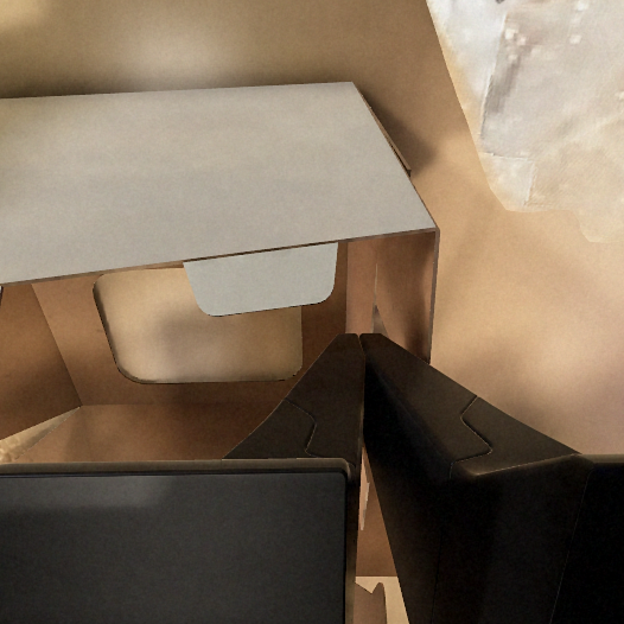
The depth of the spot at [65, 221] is 9.4 cm.
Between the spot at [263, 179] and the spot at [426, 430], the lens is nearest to the spot at [426, 430].
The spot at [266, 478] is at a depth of 3.5 cm.
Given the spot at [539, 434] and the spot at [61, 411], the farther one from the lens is the spot at [61, 411].
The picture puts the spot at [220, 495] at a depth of 3.6 cm.
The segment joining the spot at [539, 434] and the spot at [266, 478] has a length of 4.2 cm.
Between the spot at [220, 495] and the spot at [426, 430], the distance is 3.7 cm.
